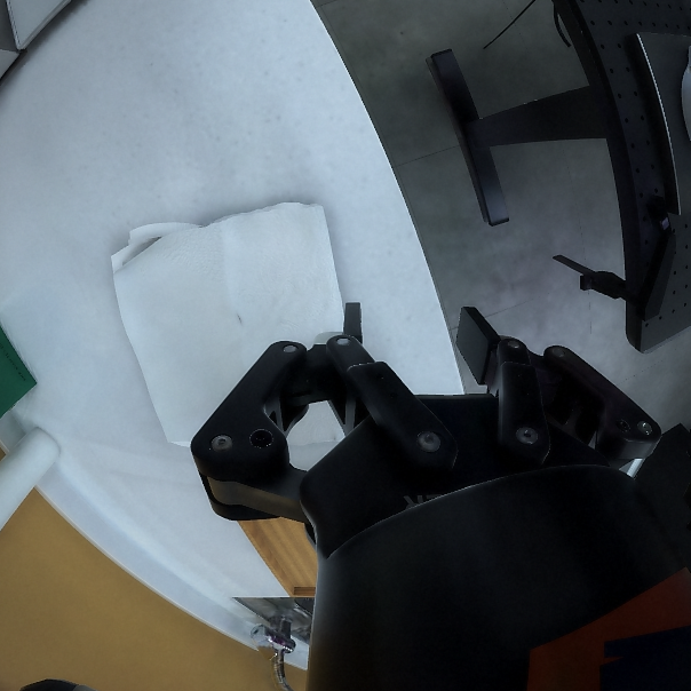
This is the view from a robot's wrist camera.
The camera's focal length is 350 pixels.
How far are the tips of the gripper jaws from the wooden tray at (267, 557)? -> 42.2 centimeters.
does the surface at (197, 319) fall within 8 centimeters of gripper tips -> Nope.
Could you tell me how far to the left or right the surface at (10, 156) is from the fingers? -> 36.8 centimeters left.
Where do I need to move, side to side and up and down, to be pointing at the surface at (239, 142)? -> 10.9 centimeters left, then 9.1 centimeters up.
Tell me whether the jaws would still fall short of the surface at (239, 142) once pushed 5 centimeters along their axis. -> Yep.
My hand camera: how far up or down to the surface at (10, 156) from my aim? -> 12.9 centimeters up.
